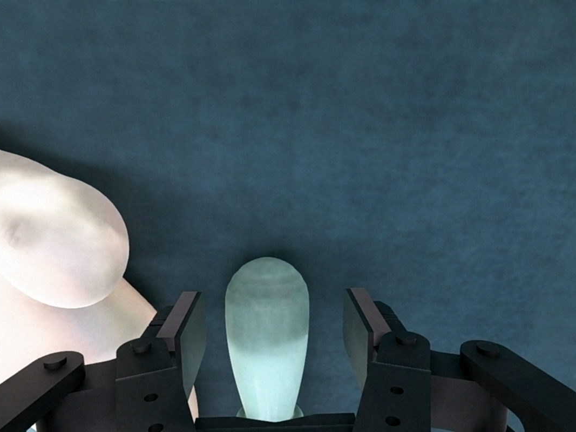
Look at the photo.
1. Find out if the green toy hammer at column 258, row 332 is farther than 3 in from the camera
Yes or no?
Yes
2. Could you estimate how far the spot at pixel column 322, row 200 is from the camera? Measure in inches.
~6.4 in
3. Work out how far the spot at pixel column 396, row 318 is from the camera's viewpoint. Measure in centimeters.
~13.3 cm
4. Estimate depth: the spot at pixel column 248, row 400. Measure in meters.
~0.157 m
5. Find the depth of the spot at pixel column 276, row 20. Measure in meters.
~0.138 m
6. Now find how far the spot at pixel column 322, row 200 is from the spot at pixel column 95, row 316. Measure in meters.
~0.090 m
